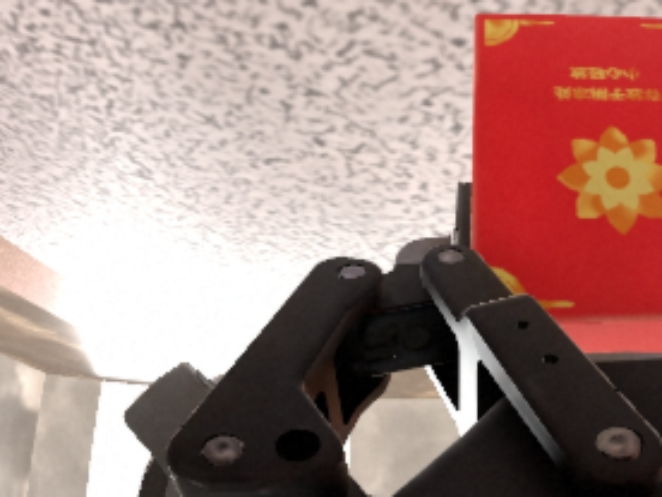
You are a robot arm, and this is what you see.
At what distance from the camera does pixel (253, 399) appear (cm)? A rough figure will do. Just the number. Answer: 9
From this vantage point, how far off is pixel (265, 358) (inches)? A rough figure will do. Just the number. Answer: 4
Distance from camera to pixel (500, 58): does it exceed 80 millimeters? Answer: Yes.
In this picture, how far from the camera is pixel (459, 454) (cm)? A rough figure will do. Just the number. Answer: 8
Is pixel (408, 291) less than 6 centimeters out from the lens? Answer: No.
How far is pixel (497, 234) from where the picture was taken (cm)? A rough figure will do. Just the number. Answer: 13
